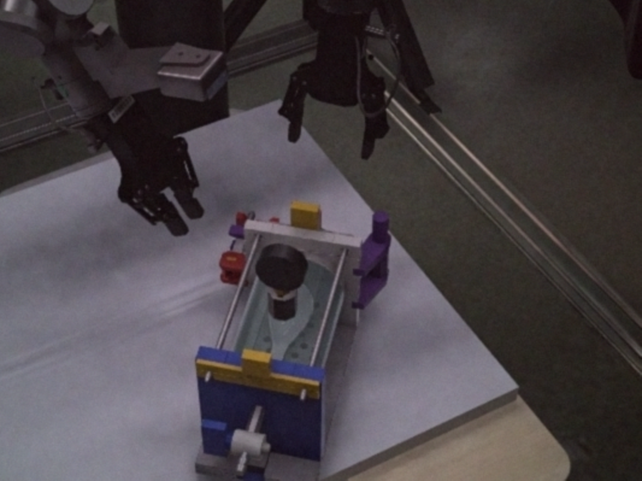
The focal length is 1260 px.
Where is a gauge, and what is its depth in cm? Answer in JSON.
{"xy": [293, 265], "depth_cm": 108.8}
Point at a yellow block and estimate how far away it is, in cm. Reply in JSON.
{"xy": [298, 211], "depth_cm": 117.4}
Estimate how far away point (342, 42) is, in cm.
118.1
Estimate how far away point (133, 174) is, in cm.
118.3
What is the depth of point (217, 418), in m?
1.137
